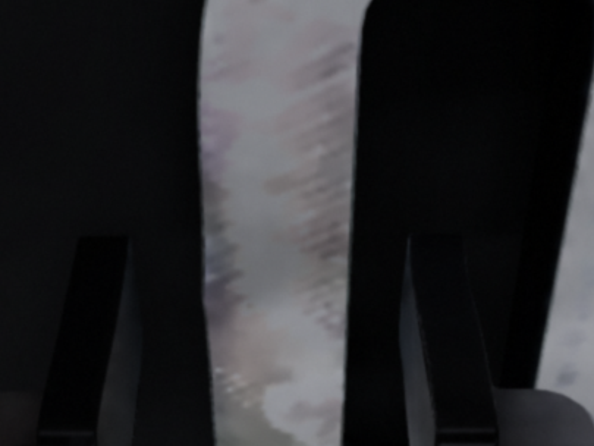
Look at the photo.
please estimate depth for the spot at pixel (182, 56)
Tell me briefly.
Roughly 14.6 cm.
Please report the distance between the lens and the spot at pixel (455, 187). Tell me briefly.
It's roughly 15.8 cm from the lens.
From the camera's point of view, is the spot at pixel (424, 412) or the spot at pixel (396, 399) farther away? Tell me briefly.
The spot at pixel (396, 399).
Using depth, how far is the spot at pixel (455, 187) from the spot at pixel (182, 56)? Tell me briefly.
I'd say 4.6 cm.
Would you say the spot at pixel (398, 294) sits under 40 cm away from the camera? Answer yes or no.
Yes
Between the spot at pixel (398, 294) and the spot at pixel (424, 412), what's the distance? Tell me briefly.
Roughly 4.8 cm.
